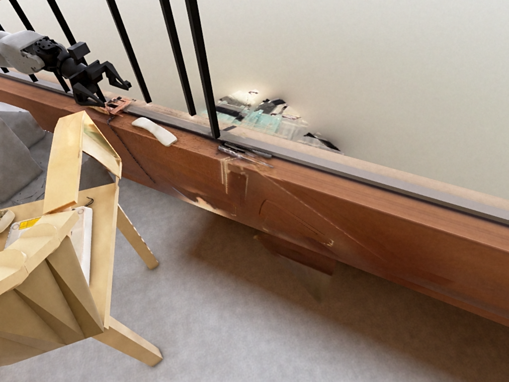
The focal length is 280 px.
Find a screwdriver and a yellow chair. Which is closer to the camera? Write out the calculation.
Screwdriver: at (236, 153), depth ~ 86.5 cm
Yellow chair: at (75, 311), depth ~ 45.5 cm
Compare the depths: 45.5 < 86.5
Closer: yellow chair
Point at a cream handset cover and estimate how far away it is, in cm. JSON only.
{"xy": [147, 125], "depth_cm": 95.5}
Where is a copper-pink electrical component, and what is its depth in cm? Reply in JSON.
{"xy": [117, 109], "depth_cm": 101.6}
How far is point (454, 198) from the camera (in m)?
0.72
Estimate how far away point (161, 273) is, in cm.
103.4
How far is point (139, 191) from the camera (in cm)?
129.0
